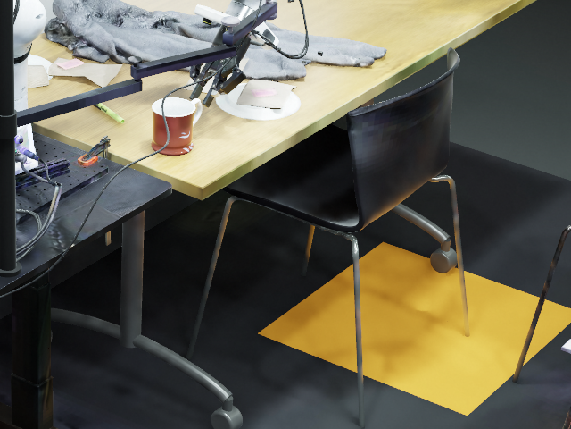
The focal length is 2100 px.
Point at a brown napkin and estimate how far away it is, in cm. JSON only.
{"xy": [98, 71], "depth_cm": 477.8}
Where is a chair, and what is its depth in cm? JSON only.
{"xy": [380, 165], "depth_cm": 477.9}
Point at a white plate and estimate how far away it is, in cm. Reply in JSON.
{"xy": [293, 100], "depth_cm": 469.3}
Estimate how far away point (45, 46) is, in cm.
488.5
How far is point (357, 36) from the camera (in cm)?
504.5
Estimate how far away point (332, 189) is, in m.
5.098
